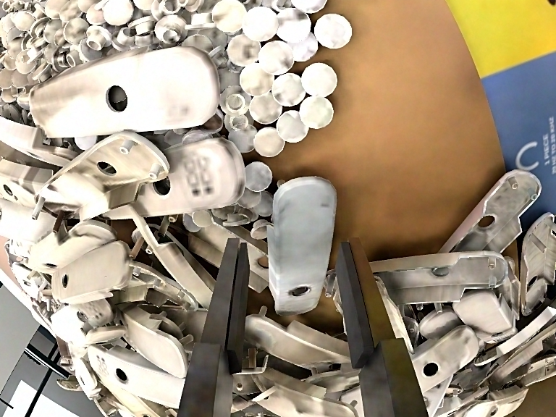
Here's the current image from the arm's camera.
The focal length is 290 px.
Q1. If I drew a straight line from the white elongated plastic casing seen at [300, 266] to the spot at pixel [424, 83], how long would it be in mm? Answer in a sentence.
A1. The distance separating the white elongated plastic casing seen at [300, 266] and the spot at pixel [424, 83] is roughly 87 mm.

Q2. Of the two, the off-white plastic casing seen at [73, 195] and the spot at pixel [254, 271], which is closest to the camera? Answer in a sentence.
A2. Of the off-white plastic casing seen at [73, 195] and the spot at pixel [254, 271], nearest the camera position is the off-white plastic casing seen at [73, 195].

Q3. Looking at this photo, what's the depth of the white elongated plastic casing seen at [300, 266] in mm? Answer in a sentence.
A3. The estimated depth of the white elongated plastic casing seen at [300, 266] from the camera is 120 mm.

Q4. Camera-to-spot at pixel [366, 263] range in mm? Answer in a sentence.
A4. Measured from the camera, the spot at pixel [366, 263] is 89 mm away.

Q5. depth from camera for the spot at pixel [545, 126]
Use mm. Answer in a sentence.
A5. Along the camera's viewing axis, the spot at pixel [545, 126] is 80 mm out.

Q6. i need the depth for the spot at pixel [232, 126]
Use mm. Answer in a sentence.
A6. The z-distance from the camera to the spot at pixel [232, 126] is 97 mm.

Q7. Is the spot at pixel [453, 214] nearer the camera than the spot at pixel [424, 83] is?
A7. no

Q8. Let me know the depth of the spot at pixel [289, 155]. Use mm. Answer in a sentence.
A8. The range from the camera to the spot at pixel [289, 155] is 109 mm.

